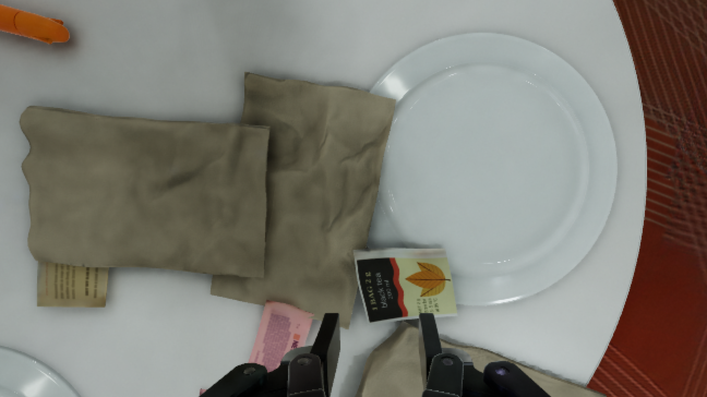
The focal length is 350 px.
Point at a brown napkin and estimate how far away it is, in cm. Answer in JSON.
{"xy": [302, 225], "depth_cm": 24.5}
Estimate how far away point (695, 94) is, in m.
0.506
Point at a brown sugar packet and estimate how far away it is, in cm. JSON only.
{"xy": [84, 290], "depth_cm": 25.2}
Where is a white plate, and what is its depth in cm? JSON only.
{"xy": [456, 157], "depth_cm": 23.5}
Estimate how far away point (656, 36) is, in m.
0.504
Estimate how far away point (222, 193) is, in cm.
24.3
